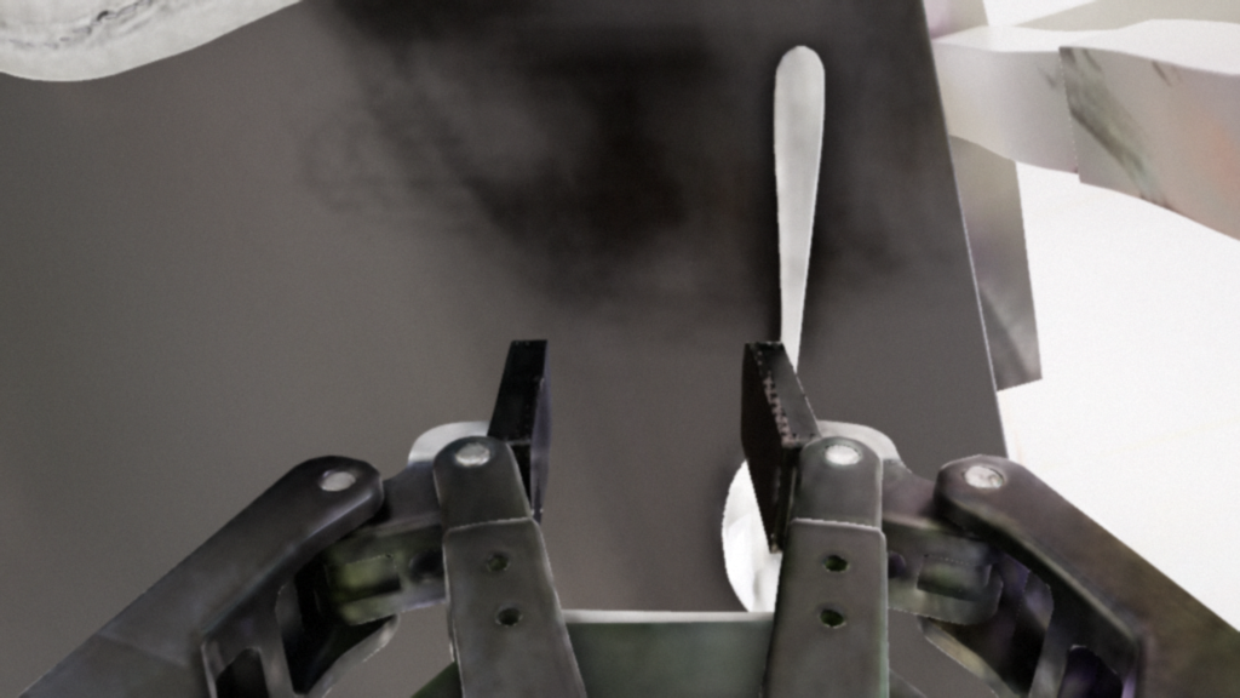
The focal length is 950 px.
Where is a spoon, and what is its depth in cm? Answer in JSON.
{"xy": [792, 104], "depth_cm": 26.1}
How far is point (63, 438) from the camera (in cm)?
29.6
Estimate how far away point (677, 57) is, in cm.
26.1
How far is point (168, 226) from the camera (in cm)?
27.5
